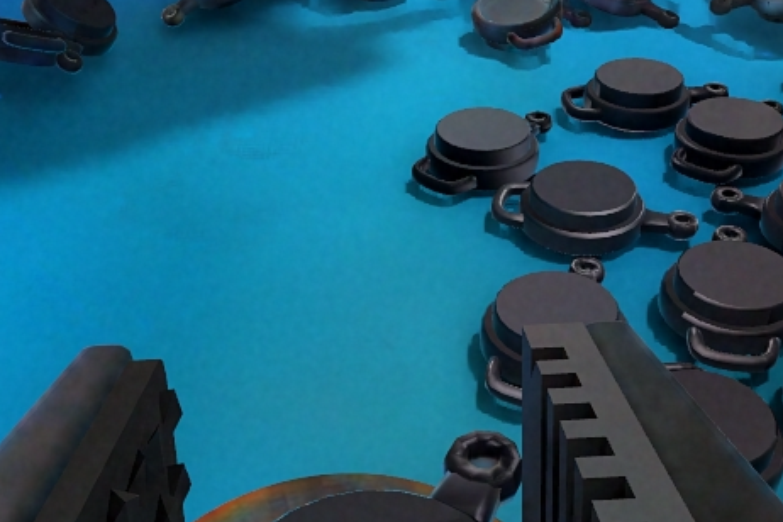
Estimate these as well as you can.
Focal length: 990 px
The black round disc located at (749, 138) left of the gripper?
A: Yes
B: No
B: No
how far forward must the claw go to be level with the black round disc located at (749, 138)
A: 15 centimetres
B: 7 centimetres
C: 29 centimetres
A: 15 centimetres
